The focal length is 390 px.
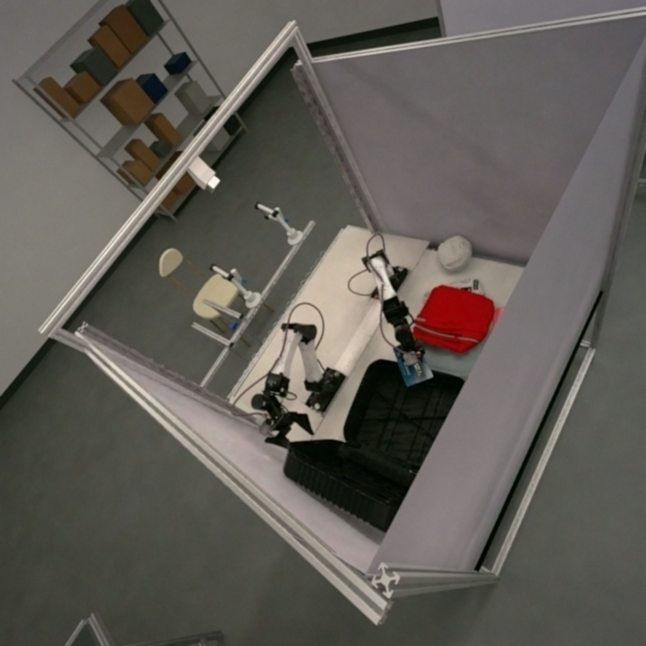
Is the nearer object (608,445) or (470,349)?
(470,349)

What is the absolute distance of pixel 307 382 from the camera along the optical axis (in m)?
1.662

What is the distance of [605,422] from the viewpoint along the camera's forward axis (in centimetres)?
193.4

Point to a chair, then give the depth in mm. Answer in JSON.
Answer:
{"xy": [225, 289], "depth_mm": 3055}

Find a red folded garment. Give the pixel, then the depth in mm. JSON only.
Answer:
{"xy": [436, 319], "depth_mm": 1660}

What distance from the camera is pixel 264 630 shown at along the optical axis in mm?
2137

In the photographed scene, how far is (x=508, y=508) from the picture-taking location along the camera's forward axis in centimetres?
193.2

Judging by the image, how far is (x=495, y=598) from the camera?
1783mm

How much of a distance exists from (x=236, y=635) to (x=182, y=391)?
1.681 meters

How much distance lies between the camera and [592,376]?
206.0 cm

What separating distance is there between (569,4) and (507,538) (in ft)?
7.863

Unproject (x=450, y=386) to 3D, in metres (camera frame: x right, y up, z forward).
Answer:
(0.498, -0.249, 1.532)

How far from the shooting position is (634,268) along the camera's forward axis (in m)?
2.240

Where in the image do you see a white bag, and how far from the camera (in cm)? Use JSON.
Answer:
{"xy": [450, 257], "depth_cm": 176.4}

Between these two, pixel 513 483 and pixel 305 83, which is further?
pixel 305 83

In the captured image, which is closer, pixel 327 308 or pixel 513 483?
pixel 513 483

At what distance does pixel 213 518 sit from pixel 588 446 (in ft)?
7.420

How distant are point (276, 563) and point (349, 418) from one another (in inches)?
51.53

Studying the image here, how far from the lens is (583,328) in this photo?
1532 mm

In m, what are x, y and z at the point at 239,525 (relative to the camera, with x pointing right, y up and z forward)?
(-0.536, -1.297, 2.509)
